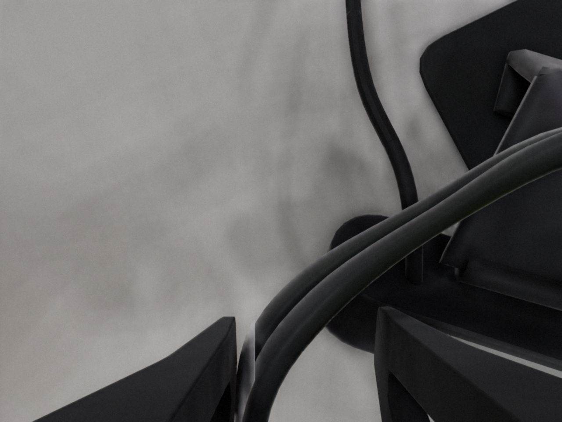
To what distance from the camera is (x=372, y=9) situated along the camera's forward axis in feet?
0.555

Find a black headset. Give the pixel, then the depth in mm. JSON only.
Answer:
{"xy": [470, 189], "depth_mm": 104}

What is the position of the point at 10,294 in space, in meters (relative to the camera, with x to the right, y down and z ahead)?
(-0.070, 0.022, 0.147)

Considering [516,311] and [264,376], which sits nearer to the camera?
[264,376]

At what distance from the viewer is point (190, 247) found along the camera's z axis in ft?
0.506

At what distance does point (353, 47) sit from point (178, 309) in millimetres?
81

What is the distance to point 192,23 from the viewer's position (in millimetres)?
161

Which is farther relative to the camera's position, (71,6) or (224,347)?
(71,6)

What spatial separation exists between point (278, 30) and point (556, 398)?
0.427 feet

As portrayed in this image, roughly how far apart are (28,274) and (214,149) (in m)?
0.059

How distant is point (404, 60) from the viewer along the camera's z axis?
6.64 inches

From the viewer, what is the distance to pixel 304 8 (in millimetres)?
166

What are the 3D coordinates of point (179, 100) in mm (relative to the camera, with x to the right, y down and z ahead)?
(-28, -31, 158)

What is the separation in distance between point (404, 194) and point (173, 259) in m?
0.065

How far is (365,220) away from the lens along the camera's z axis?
142 millimetres

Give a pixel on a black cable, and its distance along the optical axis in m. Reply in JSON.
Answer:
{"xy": [387, 134], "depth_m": 0.129}

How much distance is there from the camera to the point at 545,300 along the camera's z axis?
13.0cm

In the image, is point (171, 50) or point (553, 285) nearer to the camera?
point (553, 285)

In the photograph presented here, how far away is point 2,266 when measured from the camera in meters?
0.147
